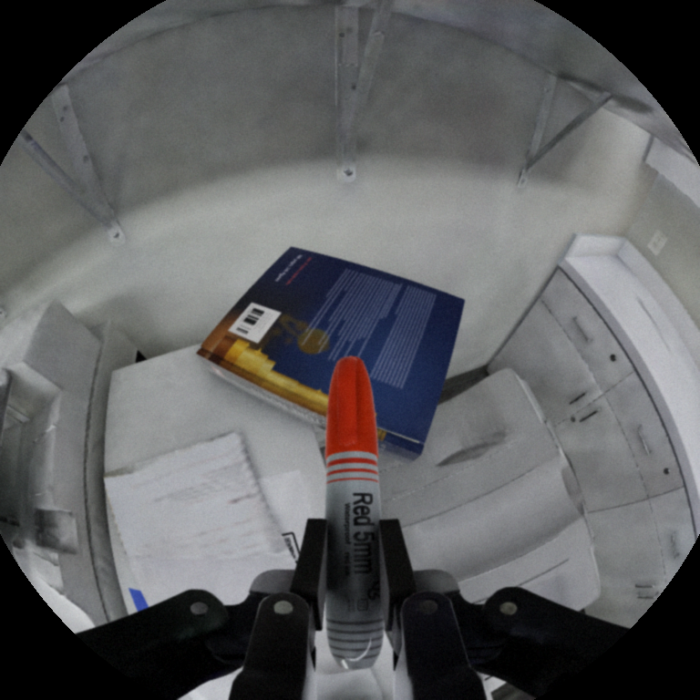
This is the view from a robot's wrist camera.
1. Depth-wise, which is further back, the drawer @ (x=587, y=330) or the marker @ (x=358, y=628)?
drawer
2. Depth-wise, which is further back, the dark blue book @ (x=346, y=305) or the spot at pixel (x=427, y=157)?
spot at pixel (x=427, y=157)
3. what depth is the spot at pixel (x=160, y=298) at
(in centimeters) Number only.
43.4
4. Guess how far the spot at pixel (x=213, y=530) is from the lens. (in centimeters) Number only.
19.5
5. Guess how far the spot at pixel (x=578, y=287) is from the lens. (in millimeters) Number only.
688
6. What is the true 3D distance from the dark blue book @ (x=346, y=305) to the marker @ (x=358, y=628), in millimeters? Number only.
270
